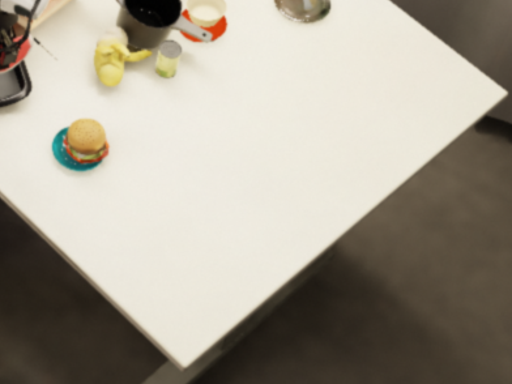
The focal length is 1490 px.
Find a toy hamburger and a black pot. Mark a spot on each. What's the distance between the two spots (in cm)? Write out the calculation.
Toy hamburger: pixel (90, 135), depth ≈ 264.5 cm
Black pot: pixel (157, 1), depth ≈ 288.5 cm
Difference across the image ≈ 29.4 cm
Depth difference = 288.5 - 264.5 = 24.0 cm
Distance = sqrt(difference across the image^2 + depth difference^2) = sqrt(29.4^2 + 24.0^2) = 38.0 cm
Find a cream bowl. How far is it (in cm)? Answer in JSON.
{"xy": [200, 11], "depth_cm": 293.0}
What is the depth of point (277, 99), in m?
2.825
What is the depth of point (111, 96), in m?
2.790
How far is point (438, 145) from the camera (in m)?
2.800
